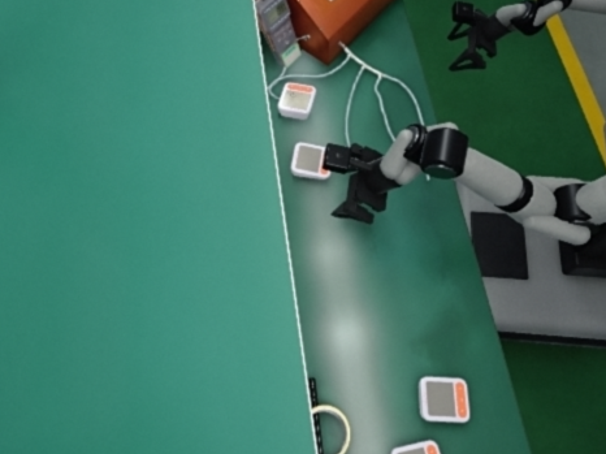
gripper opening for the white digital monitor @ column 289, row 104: 0.070m
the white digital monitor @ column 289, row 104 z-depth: 1.138m
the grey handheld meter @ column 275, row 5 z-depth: 1.102m
